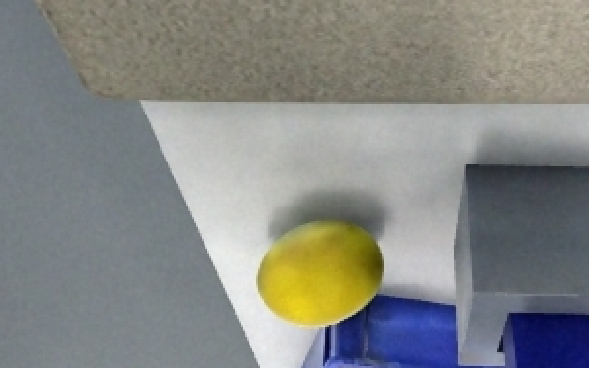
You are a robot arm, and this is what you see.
camera to the blue block at [560, 351] distance pls
A) 15.4 centimeters
B) 32.8 centimeters
B)
Between the spot at pixel [374, 46] and the grey box at [527, 265], which is further from where the shot was taken?
A) the grey box at [527, 265]
B) the spot at pixel [374, 46]
A)
How far into the scene is the spot at pixel [229, 253], counting from the camera?
A) 138.4 centimeters
B) 81.7 centimeters
C) 48.2 centimeters
C)
Distance from camera: which is greater, the spot at pixel [517, 61] or the yellow lemon at [319, 257]?
A) the spot at pixel [517, 61]
B) the yellow lemon at [319, 257]
B)
How far from the camera would you say the spot at pixel [480, 202] is?
A) 8.8 centimeters
B) 17.8 centimeters
C) 35.8 centimeters
C)
Tell me how far into the scene the spot at pixel [206, 67] sits, measured from the camera.
A) 18.2 centimeters
B) 28.2 centimeters
C) 7.5 centimeters
D) 11.7 centimeters
B)
From the viewpoint of this shot, is the spot at pixel [149, 188] under 340 centimeters away?
A) No
B) Yes
B)
How far would I have to move to get from the grey box at [527, 265] to the blue block at [560, 351] in a straight line?
A) 4.4 centimeters
B) 2.9 centimeters
A)
